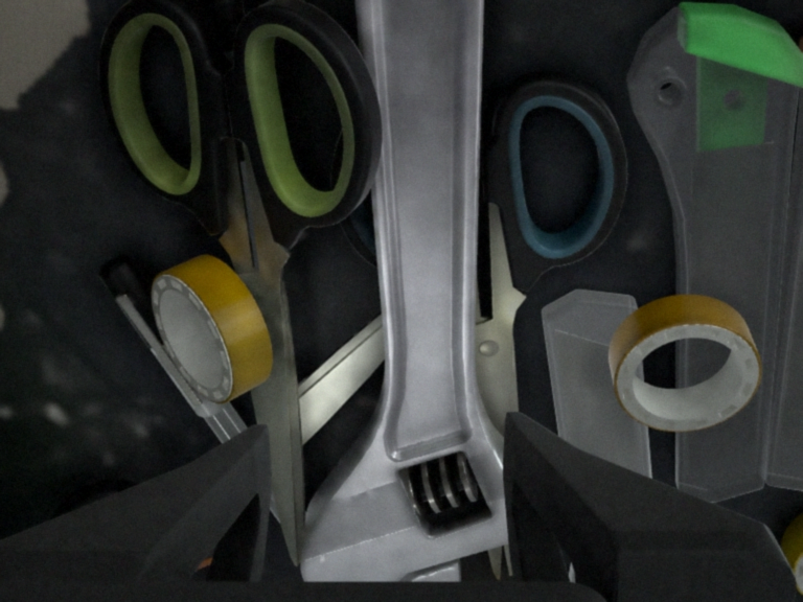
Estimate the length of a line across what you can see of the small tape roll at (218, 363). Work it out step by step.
True span ≈ 3.4 cm
Edges: (180, 264), (244, 392)
Span in pixels = √((244 - 180)² + (392 - 264)²) = 143 px
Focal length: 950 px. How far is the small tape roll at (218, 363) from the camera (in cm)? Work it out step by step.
Distance from the camera = focal length · true span / span in pixels = 950 · 3.4 / 143 = 22.6 cm
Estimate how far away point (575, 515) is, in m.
0.120
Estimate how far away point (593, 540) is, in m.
0.111
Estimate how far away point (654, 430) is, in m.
0.269
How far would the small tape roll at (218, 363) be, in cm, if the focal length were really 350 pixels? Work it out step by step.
Distance from the camera = focal length · true span / span in pixels = 350 · 3.4 / 143 = 8.3 cm
